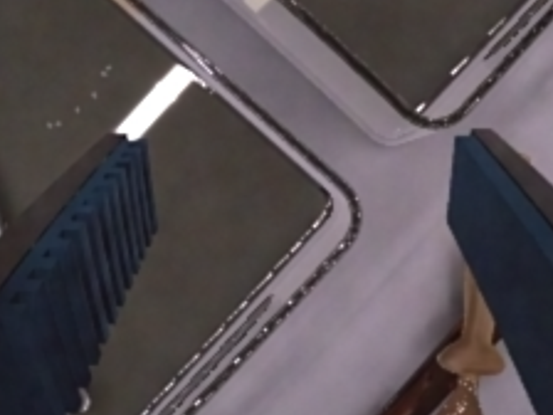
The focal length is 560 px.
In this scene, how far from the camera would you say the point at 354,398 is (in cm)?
20.3

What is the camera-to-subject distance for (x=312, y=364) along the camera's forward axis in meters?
0.20

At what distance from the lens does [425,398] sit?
0.627 ft

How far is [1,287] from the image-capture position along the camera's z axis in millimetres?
48

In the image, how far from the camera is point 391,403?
0.20 m

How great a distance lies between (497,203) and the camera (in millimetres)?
65

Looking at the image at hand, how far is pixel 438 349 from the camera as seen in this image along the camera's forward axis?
194 mm

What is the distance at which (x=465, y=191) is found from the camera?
7.9cm

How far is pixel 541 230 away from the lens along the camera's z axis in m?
0.06
